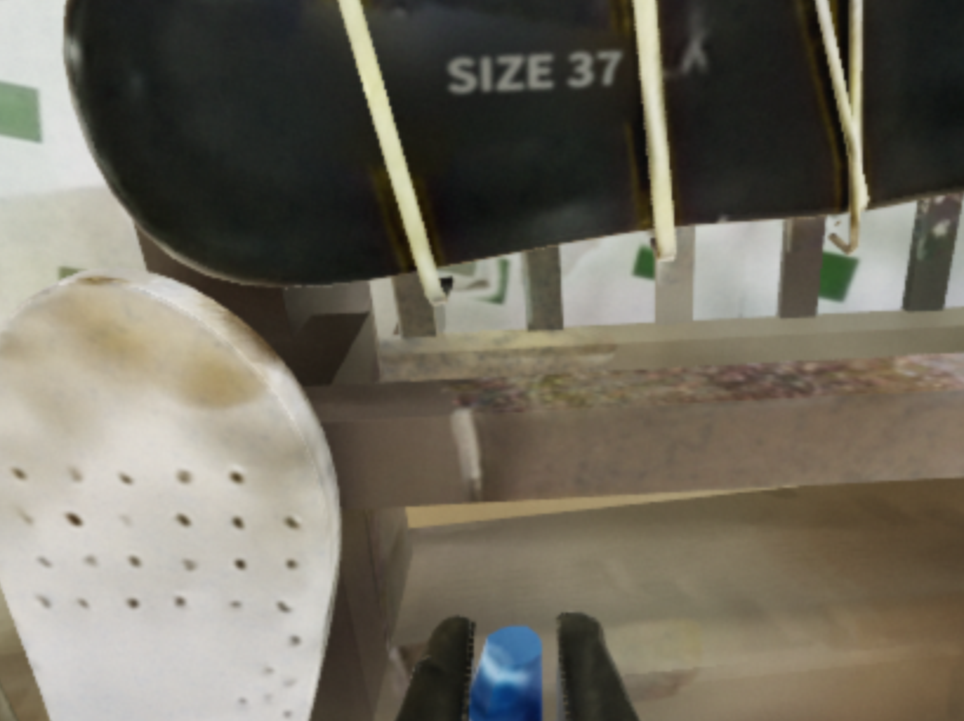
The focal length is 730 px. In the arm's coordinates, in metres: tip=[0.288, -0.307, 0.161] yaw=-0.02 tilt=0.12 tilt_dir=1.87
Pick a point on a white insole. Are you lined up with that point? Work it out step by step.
White insole: pixel (225, 561)
Going straight down, the gripper lands at: (527, 379)
Gap right in the picture: about -0.069 m
Gap up in the picture: about -0.043 m
Picture right, in the arm's axes = (cos(yaw), sin(yaw)) = (cos(-0.02), sin(-0.02)) = (1.000, -0.020)
Picture up, in the arm's axes = (-sin(yaw), cos(yaw)) = (0.020, 1.000)
Move = gap right * picture right + gap up * picture up = -0.069 * (1.000, -0.020) + (-0.043) * (0.020, 1.000) = (-0.070, -0.042) m
Goal = tip + move = (0.288, -0.307) + (-0.070, -0.042) = (0.218, -0.349) m
Length of the move = sqrt((-0.070)^2 + (-0.042)^2) = 0.082 m
Lined up (within 0.02 m)? 0.082 >= 0.02, so no
